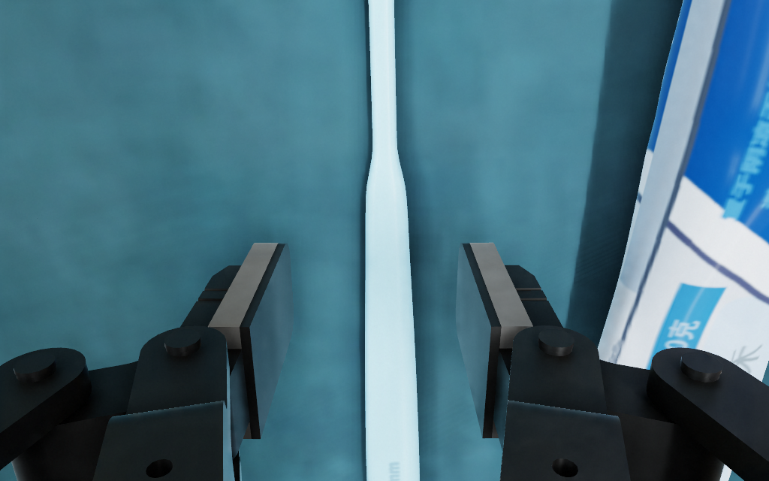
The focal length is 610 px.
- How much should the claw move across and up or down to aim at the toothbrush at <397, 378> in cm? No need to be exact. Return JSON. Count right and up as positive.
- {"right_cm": 1, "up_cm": -4}
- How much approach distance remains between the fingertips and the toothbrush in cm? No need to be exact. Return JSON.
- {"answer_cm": 2}
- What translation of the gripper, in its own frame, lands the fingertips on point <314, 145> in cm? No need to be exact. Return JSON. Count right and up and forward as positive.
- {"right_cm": -1, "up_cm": 2, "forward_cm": 3}
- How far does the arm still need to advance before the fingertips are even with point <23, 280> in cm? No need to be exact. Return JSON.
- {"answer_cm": 3}
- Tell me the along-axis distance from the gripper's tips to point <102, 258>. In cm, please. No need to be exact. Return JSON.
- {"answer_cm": 3}
